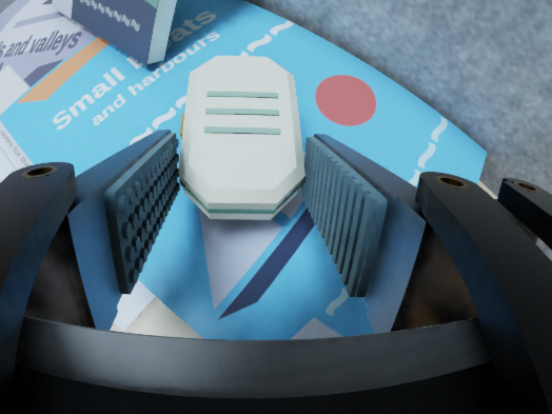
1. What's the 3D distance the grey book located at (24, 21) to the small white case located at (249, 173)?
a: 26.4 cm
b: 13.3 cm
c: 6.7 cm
a
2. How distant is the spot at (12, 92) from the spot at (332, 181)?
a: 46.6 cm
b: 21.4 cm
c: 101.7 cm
b
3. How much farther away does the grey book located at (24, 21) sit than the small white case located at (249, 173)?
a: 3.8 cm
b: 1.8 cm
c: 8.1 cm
c
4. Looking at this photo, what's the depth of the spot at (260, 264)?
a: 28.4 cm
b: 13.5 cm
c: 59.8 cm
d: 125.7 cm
b
